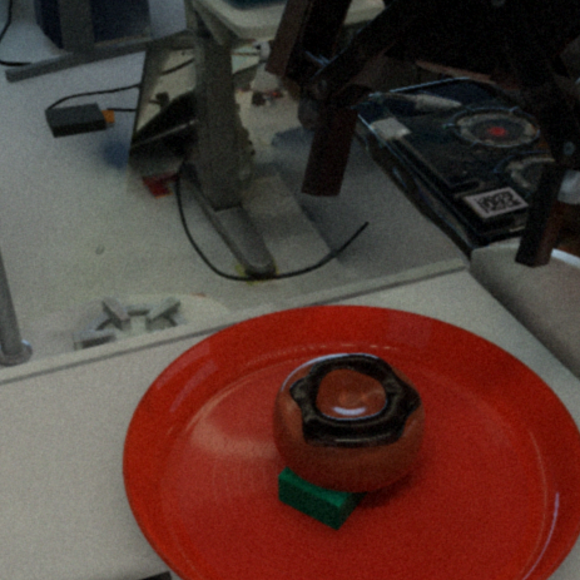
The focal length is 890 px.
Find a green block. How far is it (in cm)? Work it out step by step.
Pixel: (310, 496)
Opposite edges: (278, 487), (353, 511)
Size in the image = √((353 − 278)² + (511 − 487)²) = 79 px
Actual size ≈ 3.1 cm
Depth = focal length × actual size ÷ size in the image = 890 × 3.1 ÷ 79 = 34.9 cm
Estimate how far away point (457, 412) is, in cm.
39.7
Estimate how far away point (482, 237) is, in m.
0.854
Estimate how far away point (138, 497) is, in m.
0.342
